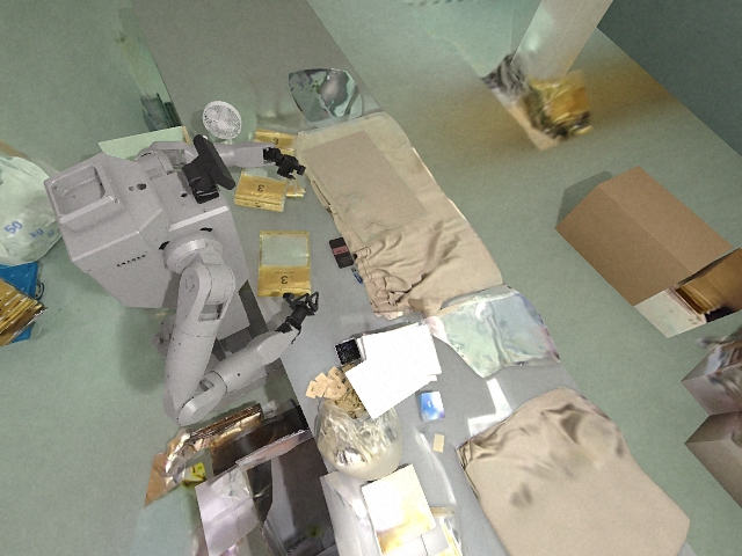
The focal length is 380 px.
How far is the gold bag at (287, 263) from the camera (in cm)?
176.8
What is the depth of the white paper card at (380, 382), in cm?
155.9
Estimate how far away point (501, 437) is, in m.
1.591
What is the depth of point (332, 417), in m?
1.460
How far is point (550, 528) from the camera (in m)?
1.458
